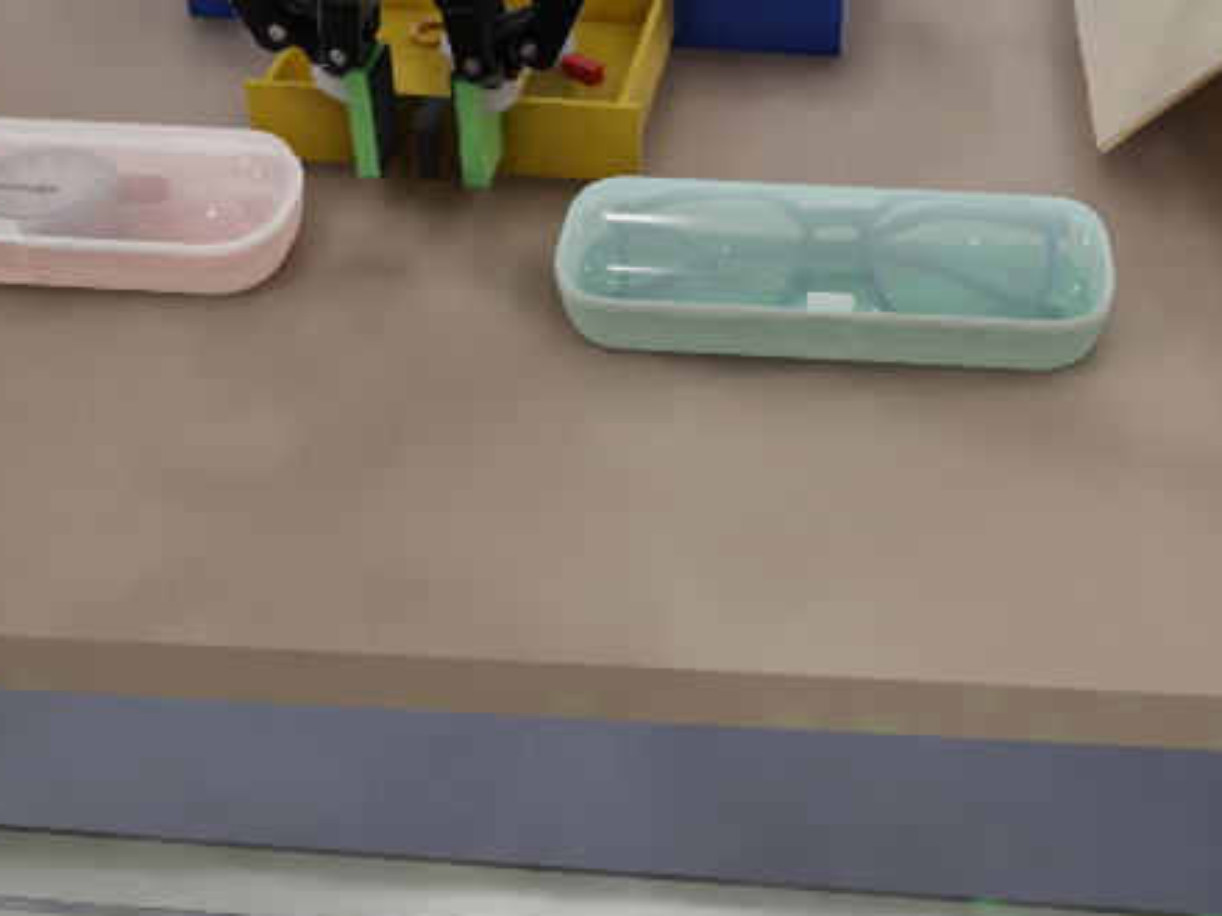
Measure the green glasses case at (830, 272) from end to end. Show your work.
Actual size ≈ 15.9 cm
Edge pixels: (553, 259), (1112, 286)
Apparent size = √((1112 - 553)² + (286 - 259)²) = 560 px
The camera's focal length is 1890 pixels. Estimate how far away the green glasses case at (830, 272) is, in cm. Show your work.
Depth = focal length × actual size / apparent size = 1890 × 15.9 / 560 = 53.7 cm
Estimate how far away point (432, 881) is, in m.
0.593
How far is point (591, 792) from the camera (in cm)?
157.4
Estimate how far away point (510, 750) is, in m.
1.608
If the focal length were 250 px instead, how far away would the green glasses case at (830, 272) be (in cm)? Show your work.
Depth = focal length × actual size / apparent size = 250 × 15.9 / 560 = 7.1 cm
